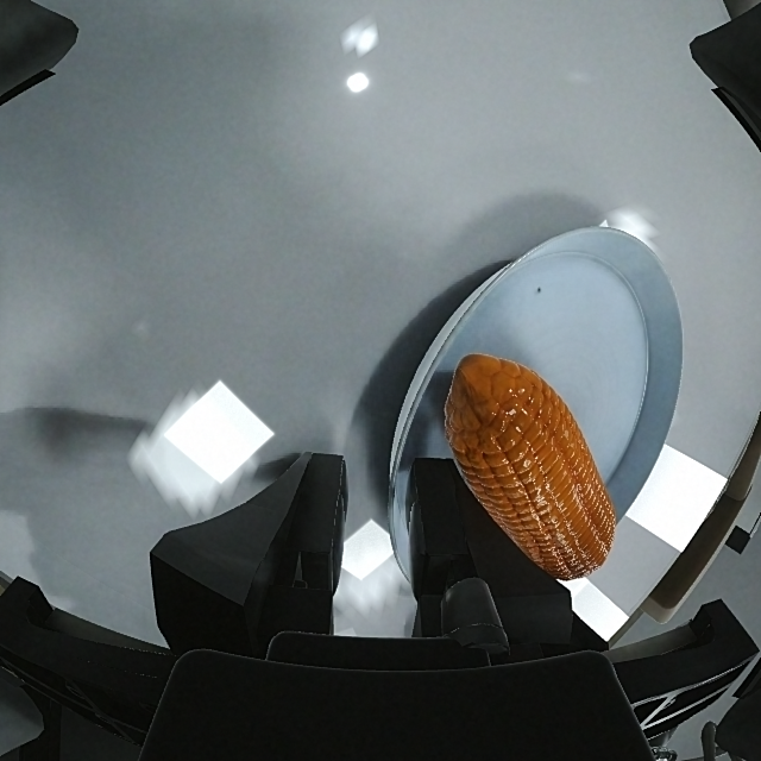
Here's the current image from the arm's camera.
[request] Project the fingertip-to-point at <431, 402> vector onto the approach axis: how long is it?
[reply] About 1.6 cm.
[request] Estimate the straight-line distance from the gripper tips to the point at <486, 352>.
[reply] About 5.8 cm.
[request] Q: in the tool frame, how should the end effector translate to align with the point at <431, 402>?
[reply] Right 1.9 cm, up 2.1 cm.
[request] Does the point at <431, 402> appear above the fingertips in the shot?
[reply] Yes.
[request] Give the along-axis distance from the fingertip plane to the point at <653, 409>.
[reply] About 6.3 cm.
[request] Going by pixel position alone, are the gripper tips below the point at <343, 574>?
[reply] No.
